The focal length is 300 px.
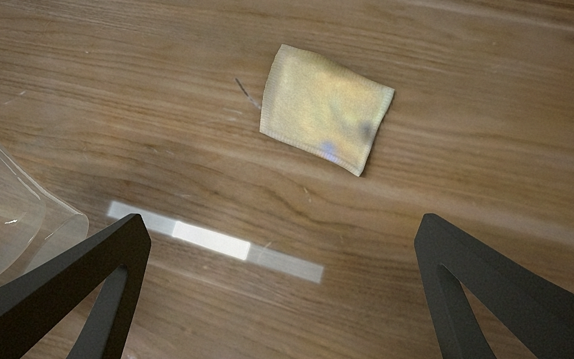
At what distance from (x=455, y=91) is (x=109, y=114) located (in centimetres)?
30.8

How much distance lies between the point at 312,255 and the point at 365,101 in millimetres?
133

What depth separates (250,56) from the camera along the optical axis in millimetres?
276

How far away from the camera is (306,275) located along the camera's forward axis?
23.9 centimetres

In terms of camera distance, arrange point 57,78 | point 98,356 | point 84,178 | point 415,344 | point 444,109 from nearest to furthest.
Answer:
1. point 98,356
2. point 415,344
3. point 444,109
4. point 84,178
5. point 57,78

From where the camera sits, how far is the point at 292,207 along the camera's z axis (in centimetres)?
25.0

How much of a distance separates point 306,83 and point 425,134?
0.11 m

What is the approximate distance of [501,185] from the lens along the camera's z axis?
0.773 ft

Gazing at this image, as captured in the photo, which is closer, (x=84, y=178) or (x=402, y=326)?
(x=402, y=326)

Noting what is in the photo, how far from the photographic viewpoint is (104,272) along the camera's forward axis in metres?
0.07

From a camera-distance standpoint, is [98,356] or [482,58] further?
[482,58]

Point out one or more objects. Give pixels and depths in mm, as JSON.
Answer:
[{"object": "yellow cloth", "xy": [340, 133], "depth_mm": 239}]

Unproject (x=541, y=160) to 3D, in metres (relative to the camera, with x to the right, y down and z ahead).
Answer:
(0.199, -0.015, 0.236)

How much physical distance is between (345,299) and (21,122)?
0.34 meters

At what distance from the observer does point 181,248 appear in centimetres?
25.3

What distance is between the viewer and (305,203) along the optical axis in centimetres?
24.9

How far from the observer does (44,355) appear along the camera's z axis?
250 millimetres

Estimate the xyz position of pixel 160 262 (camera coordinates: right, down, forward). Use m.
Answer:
(-0.107, 0.070, 0.253)
